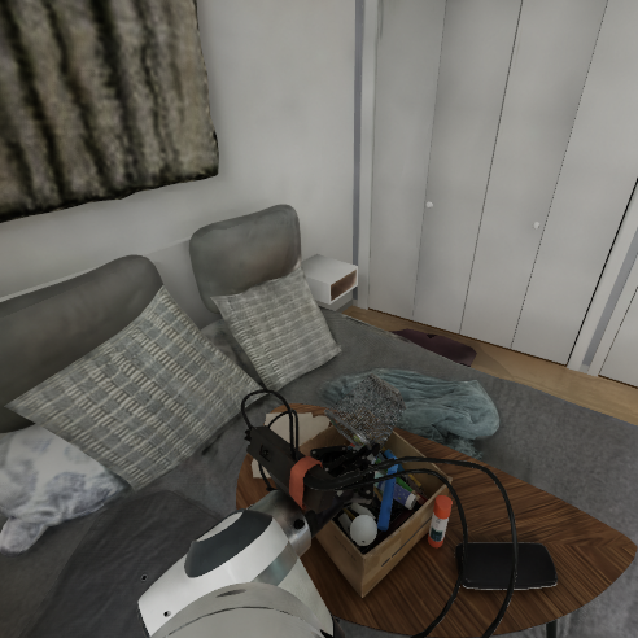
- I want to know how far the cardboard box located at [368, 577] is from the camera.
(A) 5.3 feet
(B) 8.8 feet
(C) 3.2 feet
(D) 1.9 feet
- (D)
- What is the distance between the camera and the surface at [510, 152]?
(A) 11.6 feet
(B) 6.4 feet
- (B)
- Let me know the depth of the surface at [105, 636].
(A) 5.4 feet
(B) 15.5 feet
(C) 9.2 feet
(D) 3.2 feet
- (D)
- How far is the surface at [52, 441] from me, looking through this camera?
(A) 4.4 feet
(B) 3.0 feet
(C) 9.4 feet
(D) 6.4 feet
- (A)
